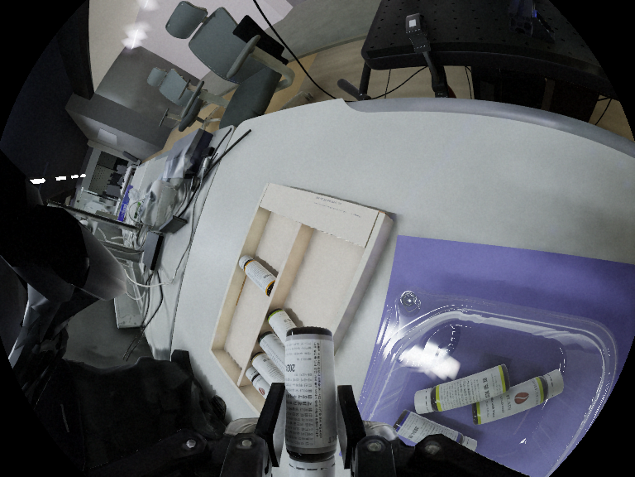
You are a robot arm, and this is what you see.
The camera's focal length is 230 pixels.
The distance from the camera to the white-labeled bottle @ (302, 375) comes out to 8.5 cm.
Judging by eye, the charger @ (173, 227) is 53.0 cm from the camera.
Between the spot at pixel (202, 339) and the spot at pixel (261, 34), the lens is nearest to the spot at pixel (202, 339).
